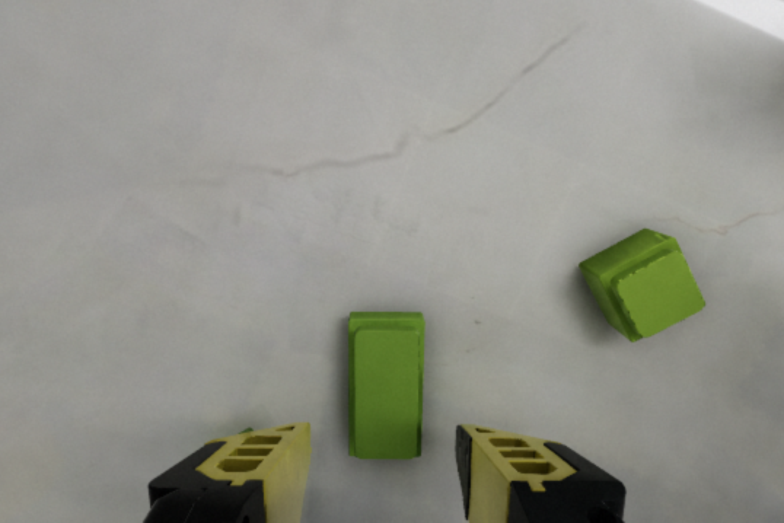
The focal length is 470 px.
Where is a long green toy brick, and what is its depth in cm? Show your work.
Location: (373, 404)
Endpoints: (386, 312), (386, 458)
Span in the image = 458 − 312 = 146 px
True span ≈ 6.3 cm
Distance = focal length × true span / span in the image = 470 × 6.3 / 146 = 20.3 cm
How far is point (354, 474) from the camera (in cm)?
21.7
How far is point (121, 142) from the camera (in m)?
0.188
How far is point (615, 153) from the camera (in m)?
0.189
